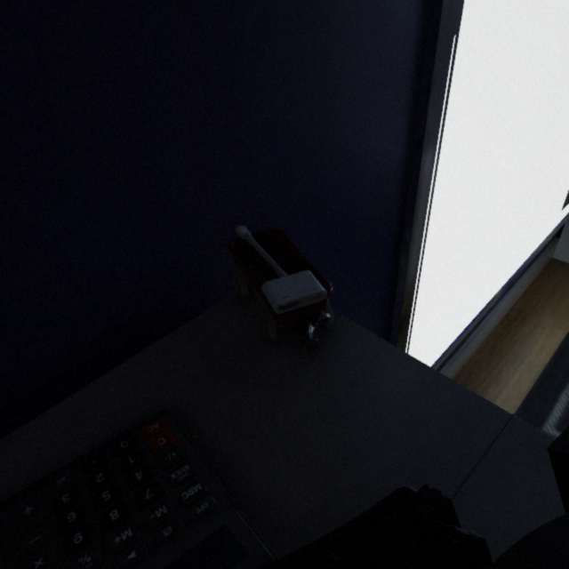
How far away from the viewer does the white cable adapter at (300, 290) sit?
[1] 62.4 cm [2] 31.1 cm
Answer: 2
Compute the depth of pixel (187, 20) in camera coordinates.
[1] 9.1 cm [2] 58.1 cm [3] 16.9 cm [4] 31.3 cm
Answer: 4
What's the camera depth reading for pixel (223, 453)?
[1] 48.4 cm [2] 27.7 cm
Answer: 2
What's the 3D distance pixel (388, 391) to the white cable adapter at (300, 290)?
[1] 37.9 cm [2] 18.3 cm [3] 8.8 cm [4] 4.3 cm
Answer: 3
